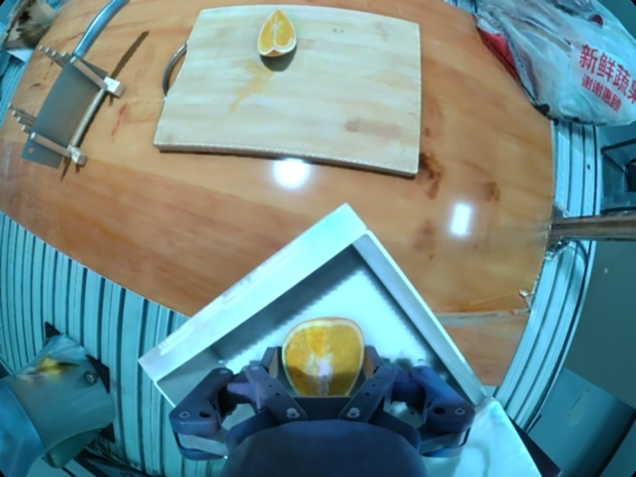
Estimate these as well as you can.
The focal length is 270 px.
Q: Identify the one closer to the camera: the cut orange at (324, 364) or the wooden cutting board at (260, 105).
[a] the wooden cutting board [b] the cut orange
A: b
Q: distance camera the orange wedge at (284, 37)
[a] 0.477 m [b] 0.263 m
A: b
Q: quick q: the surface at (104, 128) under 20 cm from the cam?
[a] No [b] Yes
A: a
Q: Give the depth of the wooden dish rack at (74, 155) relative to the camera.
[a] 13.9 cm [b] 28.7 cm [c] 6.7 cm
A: b
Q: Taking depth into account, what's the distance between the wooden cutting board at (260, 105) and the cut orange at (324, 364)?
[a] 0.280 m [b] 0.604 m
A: a
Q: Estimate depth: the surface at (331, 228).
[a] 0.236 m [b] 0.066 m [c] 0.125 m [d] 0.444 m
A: c
